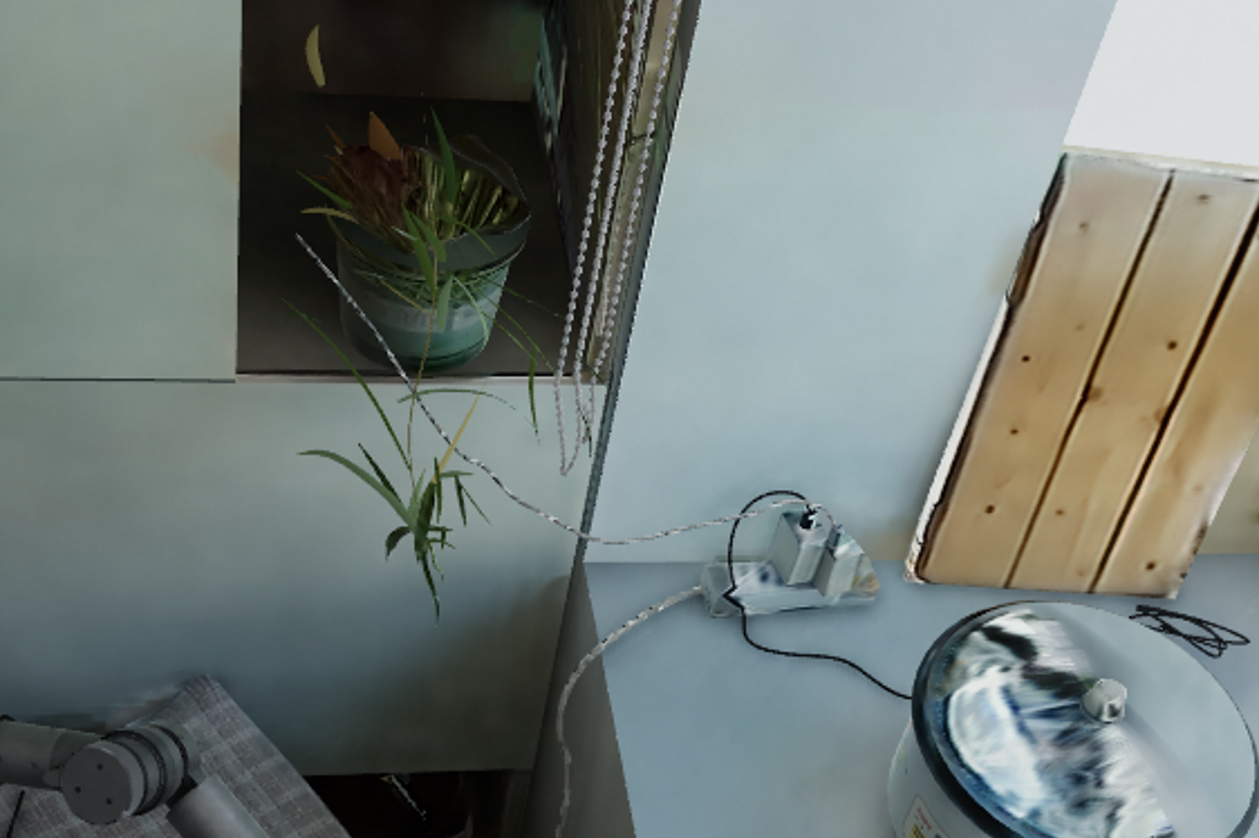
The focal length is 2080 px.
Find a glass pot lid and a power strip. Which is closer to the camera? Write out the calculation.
Glass pot lid: pixel (1103, 740), depth ≈ 162.5 cm
Power strip: pixel (836, 565), depth ≈ 185.3 cm
Comparison: 162.5 < 185.3
Closer: glass pot lid
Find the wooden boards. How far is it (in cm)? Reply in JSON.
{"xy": [1157, 343], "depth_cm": 177.5}
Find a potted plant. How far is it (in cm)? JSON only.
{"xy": [397, 238], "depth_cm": 158.9}
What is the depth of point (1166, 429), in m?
1.845
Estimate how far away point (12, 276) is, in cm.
157.0
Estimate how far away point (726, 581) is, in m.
1.875
